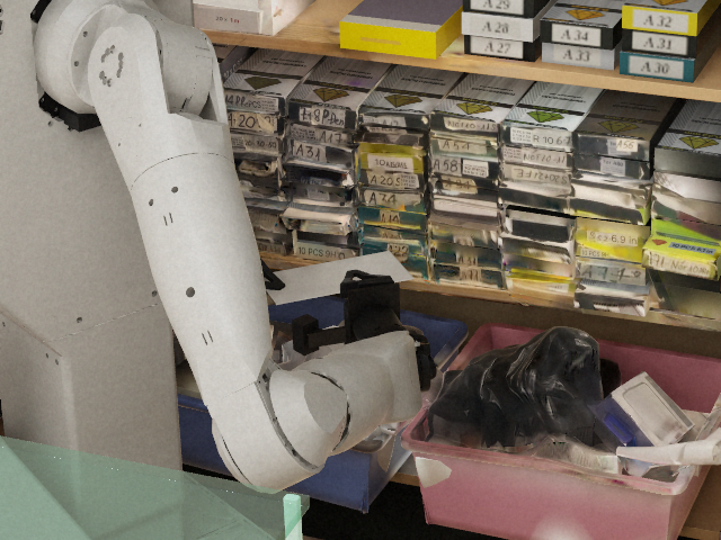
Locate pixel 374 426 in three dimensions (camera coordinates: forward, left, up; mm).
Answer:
(2480, -15, -173)

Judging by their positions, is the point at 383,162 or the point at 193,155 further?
the point at 383,162

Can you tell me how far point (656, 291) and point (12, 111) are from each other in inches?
36.08

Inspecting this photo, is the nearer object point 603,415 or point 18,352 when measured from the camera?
point 18,352

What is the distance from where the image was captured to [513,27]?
9.433 feet

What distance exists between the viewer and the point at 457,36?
298.3 centimetres

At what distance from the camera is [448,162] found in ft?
9.766

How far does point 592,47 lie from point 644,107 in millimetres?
143

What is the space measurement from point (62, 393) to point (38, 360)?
0.186ft

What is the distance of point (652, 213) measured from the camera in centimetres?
289.1

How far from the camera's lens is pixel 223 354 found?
7.422ft

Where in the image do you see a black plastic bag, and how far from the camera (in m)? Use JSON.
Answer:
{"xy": [466, 413], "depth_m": 3.059}

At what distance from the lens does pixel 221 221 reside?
2311mm

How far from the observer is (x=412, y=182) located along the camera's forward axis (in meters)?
3.019

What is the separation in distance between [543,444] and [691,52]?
554 mm

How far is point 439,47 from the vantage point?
2920 mm

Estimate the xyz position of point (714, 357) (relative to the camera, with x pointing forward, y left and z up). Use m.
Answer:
(3.305, -0.519, -0.128)

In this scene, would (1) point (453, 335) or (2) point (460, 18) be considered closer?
(2) point (460, 18)
